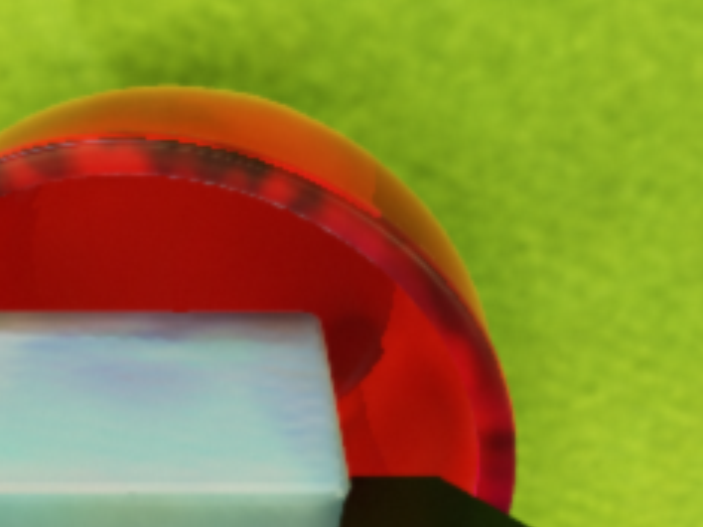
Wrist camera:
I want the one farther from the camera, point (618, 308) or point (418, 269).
point (618, 308)
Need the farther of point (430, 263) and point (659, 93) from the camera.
point (659, 93)
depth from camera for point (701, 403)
0.138 m
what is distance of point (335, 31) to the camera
0.122 m
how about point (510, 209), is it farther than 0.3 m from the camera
no
